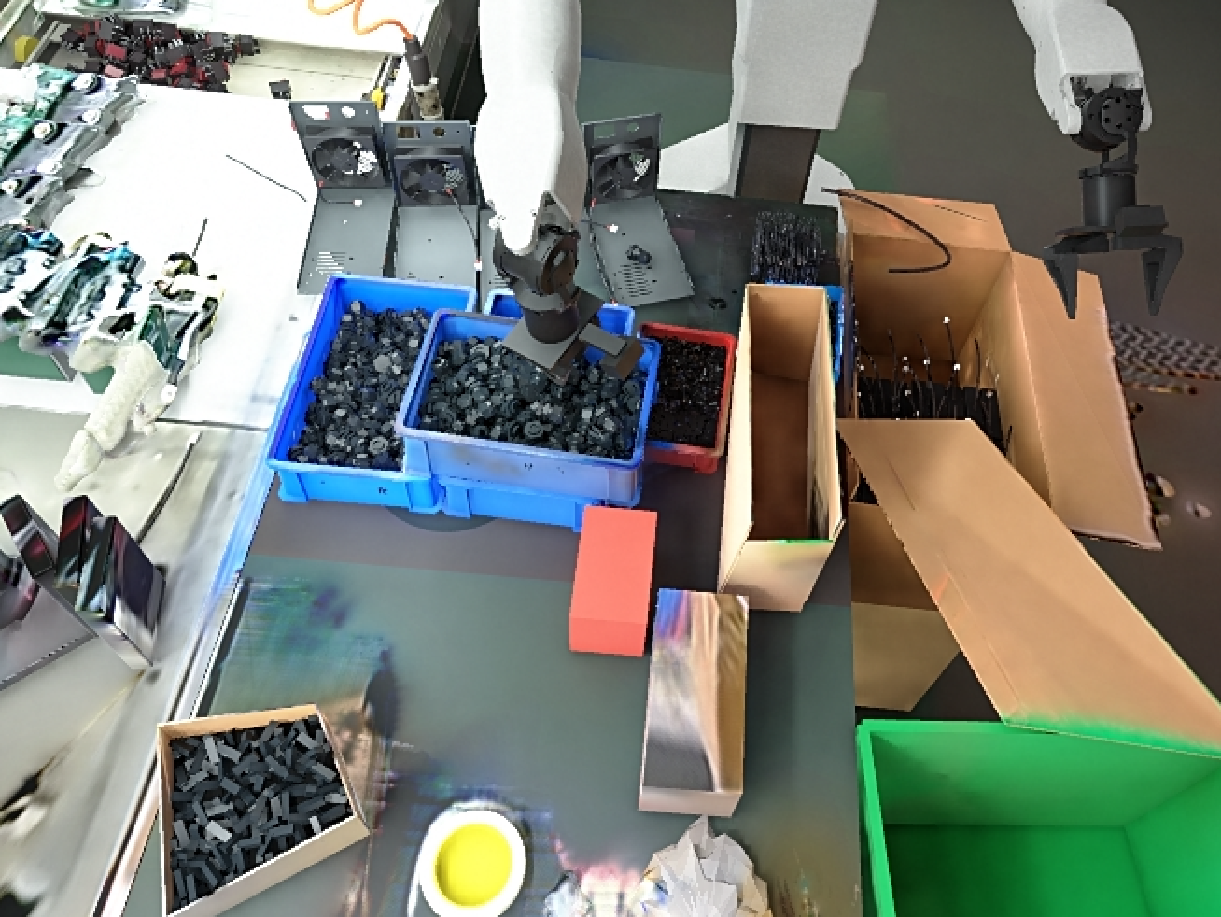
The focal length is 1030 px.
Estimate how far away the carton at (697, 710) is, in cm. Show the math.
True span ≈ 21.8 cm
Endpoints: (689, 814), (707, 592)
Span in the image = √((707 − 689)² + (814 − 592)²) = 223 px
Distance = focal length × true span ÷ span in the image = 1030 × 21.8 ÷ 223 = 100.7 cm
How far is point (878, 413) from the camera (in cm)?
152.9
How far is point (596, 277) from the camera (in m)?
1.463
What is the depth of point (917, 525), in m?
1.231
